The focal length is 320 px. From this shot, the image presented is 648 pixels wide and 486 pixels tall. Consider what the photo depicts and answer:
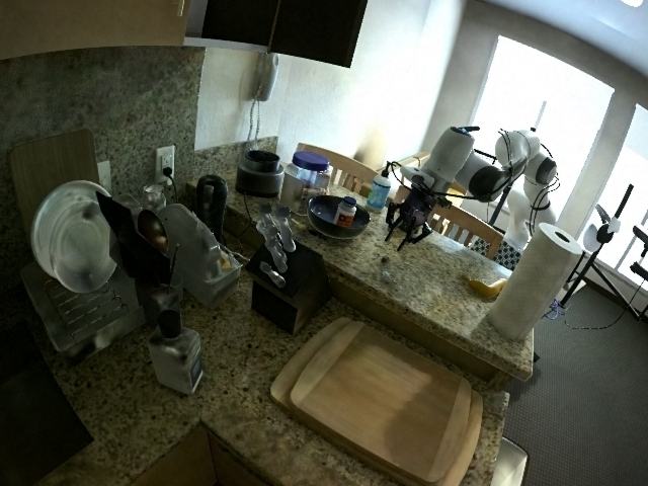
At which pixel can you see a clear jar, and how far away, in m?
[294,183], 0.963 m

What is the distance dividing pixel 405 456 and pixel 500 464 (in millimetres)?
477

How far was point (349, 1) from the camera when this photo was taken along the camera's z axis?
0.474 meters

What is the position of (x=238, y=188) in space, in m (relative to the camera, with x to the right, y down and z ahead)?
(-0.284, -0.180, 1.033)

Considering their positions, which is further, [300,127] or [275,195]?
[300,127]

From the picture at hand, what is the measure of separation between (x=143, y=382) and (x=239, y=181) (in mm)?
693

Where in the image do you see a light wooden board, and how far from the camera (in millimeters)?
(279, 383), 603 millimeters

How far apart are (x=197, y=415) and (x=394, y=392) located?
0.400 meters

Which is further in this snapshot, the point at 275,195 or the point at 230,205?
the point at 275,195

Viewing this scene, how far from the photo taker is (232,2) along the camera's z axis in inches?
26.70

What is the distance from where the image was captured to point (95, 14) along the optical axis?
0.309m

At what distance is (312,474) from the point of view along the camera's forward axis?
1.529 feet

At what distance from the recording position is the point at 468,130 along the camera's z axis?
5.279ft

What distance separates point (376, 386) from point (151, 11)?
2.729 ft

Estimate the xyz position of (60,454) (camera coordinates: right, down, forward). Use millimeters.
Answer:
(-608, 487, 446)

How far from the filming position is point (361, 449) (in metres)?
0.502

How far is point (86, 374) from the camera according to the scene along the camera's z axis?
492 mm

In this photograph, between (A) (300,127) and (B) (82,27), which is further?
(A) (300,127)

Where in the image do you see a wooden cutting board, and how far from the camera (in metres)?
[384, 407], 0.584 metres

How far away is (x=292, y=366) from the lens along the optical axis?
0.646 m

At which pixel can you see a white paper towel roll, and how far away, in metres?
[549, 267], 0.603 metres
